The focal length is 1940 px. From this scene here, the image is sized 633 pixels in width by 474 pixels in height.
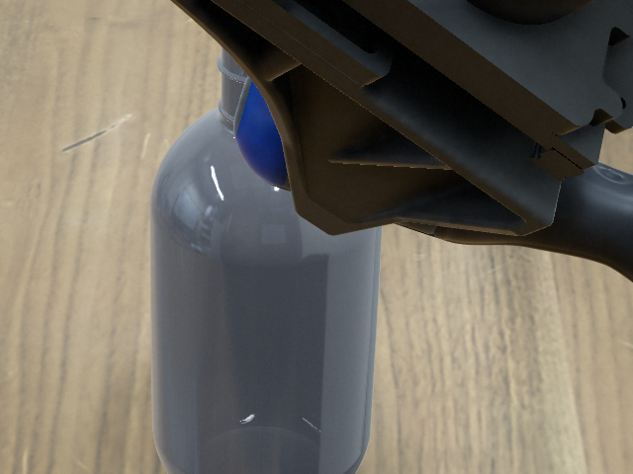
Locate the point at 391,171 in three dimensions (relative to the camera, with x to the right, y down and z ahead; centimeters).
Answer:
(1.6, -1.4, 41.6)

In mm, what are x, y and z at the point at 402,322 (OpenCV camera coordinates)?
(28, 28, 636)

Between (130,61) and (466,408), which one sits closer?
(466,408)

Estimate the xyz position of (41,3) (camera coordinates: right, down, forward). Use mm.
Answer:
(-119, -101, 837)

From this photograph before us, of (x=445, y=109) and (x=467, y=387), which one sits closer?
(x=445, y=109)

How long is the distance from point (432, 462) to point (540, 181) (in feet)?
0.669

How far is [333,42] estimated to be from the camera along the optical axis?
350 mm

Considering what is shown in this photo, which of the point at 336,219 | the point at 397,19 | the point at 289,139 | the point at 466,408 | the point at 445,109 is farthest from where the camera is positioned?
the point at 466,408

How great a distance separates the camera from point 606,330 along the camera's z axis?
2.088 feet

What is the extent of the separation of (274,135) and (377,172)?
2.9cm

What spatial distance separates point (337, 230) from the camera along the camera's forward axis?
1.468 ft

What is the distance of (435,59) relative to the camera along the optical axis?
353 mm

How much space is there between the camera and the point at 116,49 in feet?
2.627

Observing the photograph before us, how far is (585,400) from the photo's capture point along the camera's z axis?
0.603m

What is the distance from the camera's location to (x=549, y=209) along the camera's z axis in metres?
0.385

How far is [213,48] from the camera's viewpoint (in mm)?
804

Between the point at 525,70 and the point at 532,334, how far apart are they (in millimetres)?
286

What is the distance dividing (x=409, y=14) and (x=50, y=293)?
0.323m

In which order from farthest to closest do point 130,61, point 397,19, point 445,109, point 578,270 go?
1. point 130,61
2. point 578,270
3. point 445,109
4. point 397,19

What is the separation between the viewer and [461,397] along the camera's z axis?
0.602 metres

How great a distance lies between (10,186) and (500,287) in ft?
0.601

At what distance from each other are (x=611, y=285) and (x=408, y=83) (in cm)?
30.5

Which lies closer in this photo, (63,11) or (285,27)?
(285,27)
